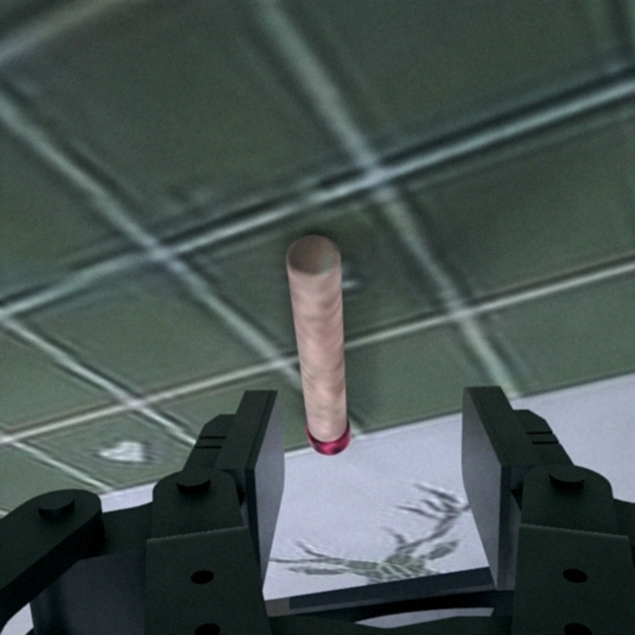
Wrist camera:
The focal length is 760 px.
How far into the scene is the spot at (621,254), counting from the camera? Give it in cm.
15.7 centimeters
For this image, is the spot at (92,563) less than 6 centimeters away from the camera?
no
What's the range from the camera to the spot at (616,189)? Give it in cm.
14.1 centimeters
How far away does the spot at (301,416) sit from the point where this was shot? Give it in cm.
21.7 centimeters
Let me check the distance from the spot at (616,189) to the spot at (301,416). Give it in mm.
109 millimeters
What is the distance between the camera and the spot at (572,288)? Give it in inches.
6.6 inches
